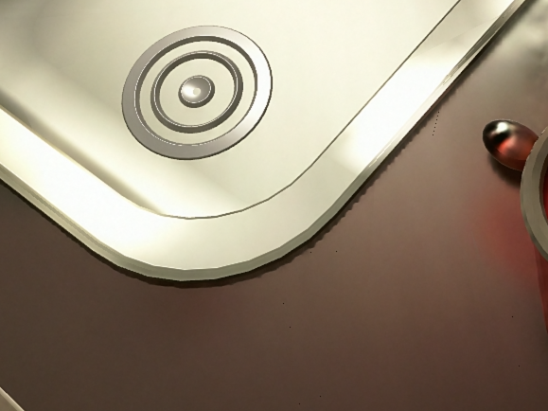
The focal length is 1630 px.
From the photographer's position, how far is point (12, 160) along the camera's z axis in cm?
77.3

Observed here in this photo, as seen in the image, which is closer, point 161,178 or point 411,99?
point 411,99

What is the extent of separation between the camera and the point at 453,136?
2.384 feet

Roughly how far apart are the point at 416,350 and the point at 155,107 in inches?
12.64

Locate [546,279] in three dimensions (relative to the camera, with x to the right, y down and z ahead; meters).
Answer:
(0.101, 0.028, 0.604)

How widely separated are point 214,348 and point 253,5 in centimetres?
32.6

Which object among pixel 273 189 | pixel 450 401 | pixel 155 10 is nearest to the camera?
pixel 450 401

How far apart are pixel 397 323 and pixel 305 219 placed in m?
0.068

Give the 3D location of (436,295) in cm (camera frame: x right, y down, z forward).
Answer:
(6.9, 3.8, 69.4)

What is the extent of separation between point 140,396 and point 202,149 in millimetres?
261

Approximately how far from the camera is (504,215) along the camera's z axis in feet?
2.311

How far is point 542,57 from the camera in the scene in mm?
735

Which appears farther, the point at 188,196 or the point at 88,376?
the point at 188,196

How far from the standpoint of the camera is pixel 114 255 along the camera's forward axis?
0.734m

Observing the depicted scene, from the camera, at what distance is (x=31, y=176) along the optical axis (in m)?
0.767

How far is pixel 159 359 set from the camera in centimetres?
70.8

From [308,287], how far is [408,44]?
0.892 feet

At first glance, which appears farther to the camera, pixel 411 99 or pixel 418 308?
pixel 411 99

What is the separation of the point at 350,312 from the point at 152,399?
0.093 metres

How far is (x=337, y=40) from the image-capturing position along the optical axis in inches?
37.45

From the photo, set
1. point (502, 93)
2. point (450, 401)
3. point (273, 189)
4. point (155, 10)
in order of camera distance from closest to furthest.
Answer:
point (450, 401) → point (502, 93) → point (273, 189) → point (155, 10)

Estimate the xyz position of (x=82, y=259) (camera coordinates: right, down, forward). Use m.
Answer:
(-0.087, 0.025, 0.738)

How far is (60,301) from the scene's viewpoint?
0.730 metres
